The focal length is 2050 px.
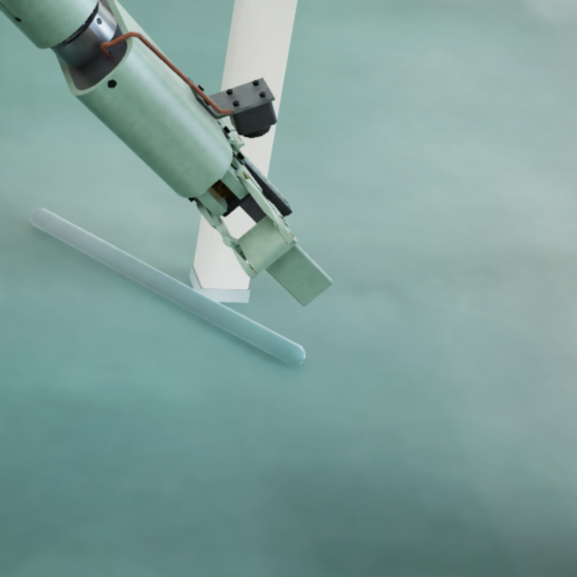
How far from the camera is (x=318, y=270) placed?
3.875 ft

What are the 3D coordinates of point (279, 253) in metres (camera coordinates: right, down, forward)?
(-0.005, -0.019, 1.139)

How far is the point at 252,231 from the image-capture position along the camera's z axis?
1.157m

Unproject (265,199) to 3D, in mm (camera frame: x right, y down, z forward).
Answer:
(-13, -50, 1151)

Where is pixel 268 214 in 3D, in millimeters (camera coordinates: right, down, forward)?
(-11, -41, 1142)

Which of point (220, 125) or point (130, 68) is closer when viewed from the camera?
point (130, 68)

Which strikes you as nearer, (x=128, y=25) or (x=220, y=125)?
(x=128, y=25)

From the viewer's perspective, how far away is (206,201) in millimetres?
1149

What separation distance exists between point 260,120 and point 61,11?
13.9cm

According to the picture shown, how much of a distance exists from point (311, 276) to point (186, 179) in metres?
0.100

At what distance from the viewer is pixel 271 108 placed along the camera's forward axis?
1.166 metres

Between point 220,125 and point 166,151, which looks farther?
point 220,125

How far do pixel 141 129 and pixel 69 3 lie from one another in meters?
0.078

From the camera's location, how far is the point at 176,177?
3.717ft

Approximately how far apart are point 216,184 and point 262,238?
0.143ft

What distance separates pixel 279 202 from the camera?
125.7 centimetres

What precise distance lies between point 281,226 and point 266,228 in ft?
0.046

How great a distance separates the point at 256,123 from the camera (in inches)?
46.00

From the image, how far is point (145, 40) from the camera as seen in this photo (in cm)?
110.7

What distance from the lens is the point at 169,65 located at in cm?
112.2

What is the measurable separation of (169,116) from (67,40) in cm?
7.6
